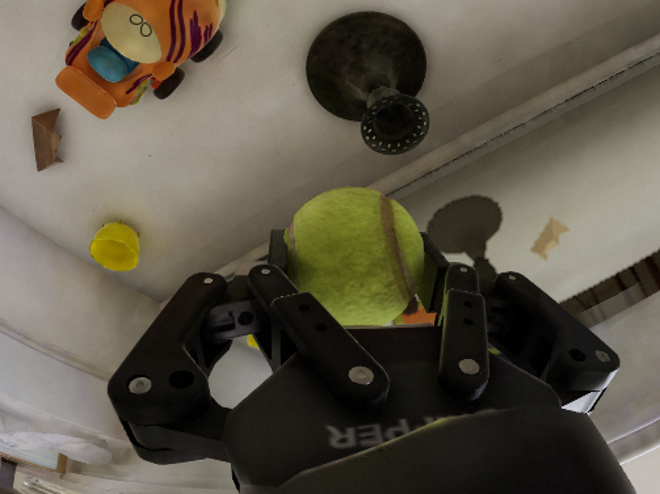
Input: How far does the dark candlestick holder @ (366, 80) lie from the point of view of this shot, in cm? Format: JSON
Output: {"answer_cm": 23.0}
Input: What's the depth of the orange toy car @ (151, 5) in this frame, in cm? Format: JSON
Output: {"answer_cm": 16.0}
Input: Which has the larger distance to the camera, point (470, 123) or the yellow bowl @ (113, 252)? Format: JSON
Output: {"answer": "yellow bowl @ (113, 252)"}
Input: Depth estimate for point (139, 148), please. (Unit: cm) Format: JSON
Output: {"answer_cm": 29.7}
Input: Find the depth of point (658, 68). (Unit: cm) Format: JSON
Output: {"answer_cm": 21.8}
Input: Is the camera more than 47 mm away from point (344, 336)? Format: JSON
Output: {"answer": true}
